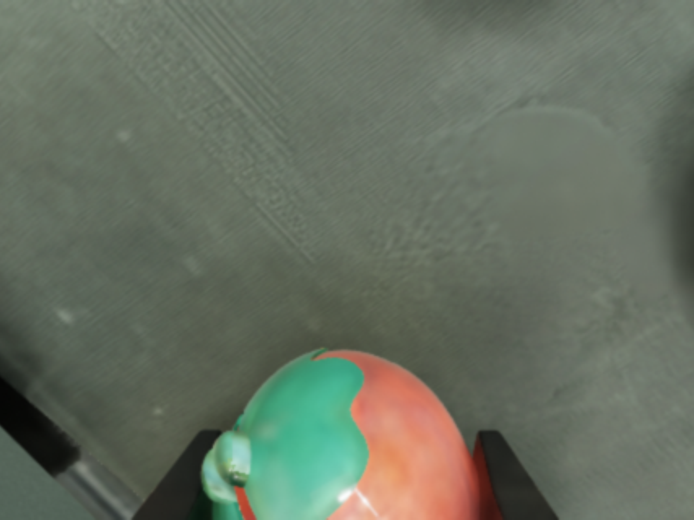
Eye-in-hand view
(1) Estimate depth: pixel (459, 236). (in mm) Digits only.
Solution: 138
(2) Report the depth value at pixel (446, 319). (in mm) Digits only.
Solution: 145
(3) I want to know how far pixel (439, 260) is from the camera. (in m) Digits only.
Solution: 0.140
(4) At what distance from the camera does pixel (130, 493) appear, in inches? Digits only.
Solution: 7.0
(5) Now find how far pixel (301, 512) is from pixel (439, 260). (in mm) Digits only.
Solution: 75
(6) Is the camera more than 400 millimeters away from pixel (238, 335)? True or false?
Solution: False
